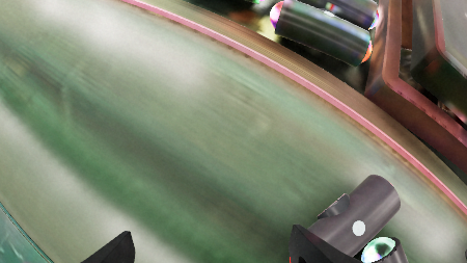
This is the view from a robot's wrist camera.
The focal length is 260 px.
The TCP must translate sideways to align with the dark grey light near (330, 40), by 12.0 centimeters right.
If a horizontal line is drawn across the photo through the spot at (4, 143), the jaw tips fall below it.
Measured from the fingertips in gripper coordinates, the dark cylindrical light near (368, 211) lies 12.5 centimeters right, 2.9 centimeters down and 5.1 centimeters forward.
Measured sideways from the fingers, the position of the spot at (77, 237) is 12.5 centimeters left.
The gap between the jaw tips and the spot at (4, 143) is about 28.2 centimeters.
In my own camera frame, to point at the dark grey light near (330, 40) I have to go up.
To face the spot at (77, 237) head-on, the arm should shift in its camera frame down.
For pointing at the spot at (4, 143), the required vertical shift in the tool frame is down.
